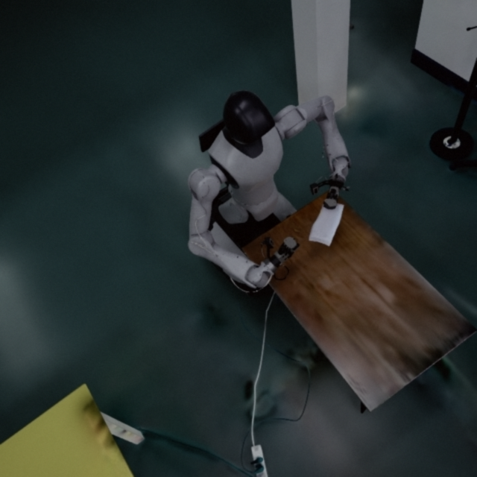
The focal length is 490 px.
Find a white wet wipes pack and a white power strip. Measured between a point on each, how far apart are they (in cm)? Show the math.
White wet wipes pack: pixel (321, 229), depth ≈ 232.4 cm
White power strip: pixel (257, 449), depth ≈ 269.8 cm
Offset across the image ≈ 124.8 cm
Depth offset = 269.8 - 232.4 = 37.4 cm
Distance = sqrt(offset across the image^2 + depth offset^2) = sqrt(124.8^2 + 37.4^2) = 130.3 cm
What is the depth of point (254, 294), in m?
3.13
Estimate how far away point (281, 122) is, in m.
2.17
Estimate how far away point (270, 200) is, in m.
2.47
